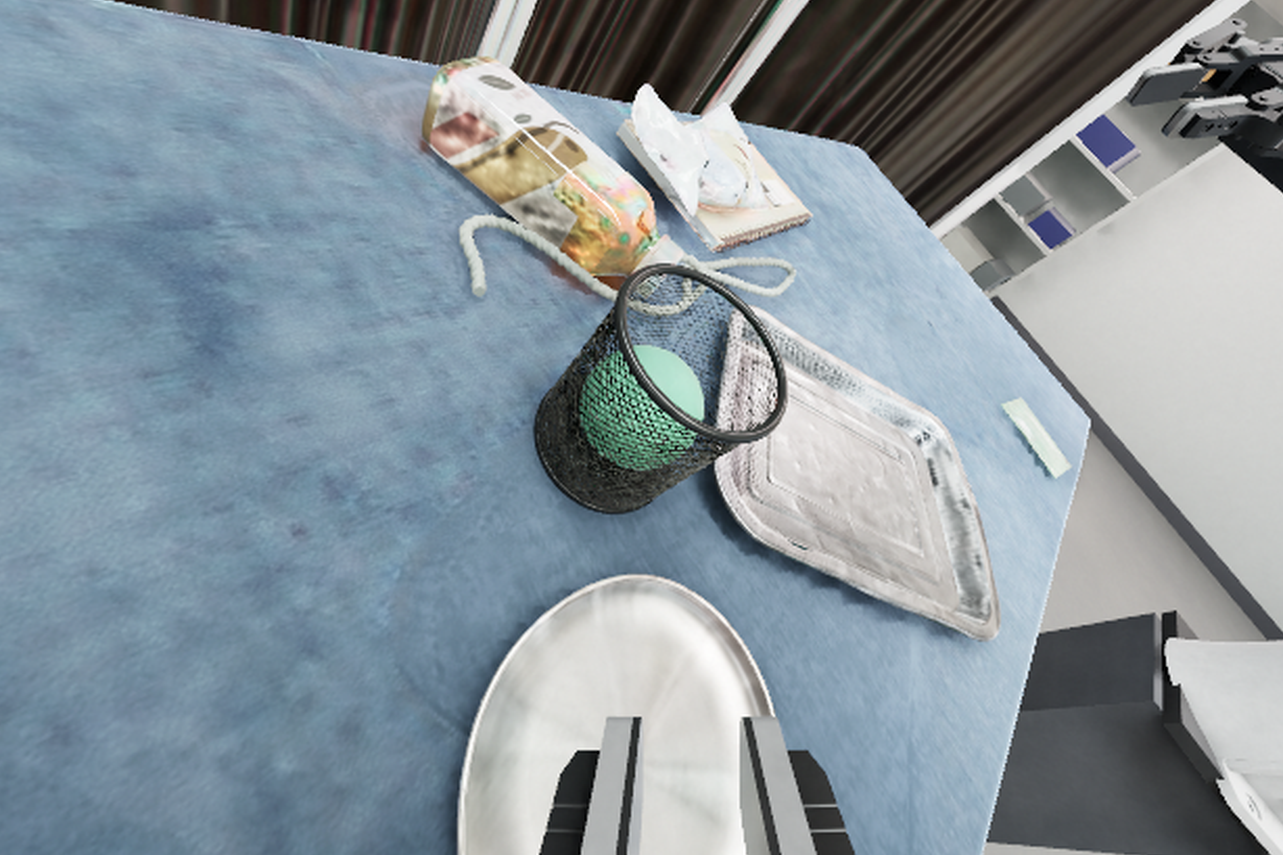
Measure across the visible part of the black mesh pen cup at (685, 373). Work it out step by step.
Physical span ~ 12.5 cm
Edge pixels: (591, 509), (739, 298)
Span in the image = sqrt((739 - 591)**2 + (509 - 298)**2) = 258 px
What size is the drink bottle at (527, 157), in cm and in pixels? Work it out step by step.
Physical span ~ 15.6 cm
Edge pixels: (433, 77), (644, 256)
Span in the image = sqrt((644 - 433)**2 + (256 - 77)**2) = 277 px
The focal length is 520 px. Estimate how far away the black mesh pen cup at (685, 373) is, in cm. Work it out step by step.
Distance = focal length * physical span / span in the image = 520 * 12.5 / 258 = 25.2 cm
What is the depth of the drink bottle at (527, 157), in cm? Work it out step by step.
Distance = focal length * physical span / span in the image = 520 * 15.6 / 277 = 29.3 cm
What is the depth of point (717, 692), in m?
0.240
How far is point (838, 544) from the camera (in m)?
0.340
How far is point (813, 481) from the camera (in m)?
0.360
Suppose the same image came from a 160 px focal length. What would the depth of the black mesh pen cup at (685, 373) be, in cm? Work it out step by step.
Distance = focal length * physical span / span in the image = 160 * 12.5 / 258 = 7.8 cm
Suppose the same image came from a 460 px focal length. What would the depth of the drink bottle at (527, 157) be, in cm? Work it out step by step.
Distance = focal length * physical span / span in the image = 460 * 15.6 / 277 = 25.9 cm
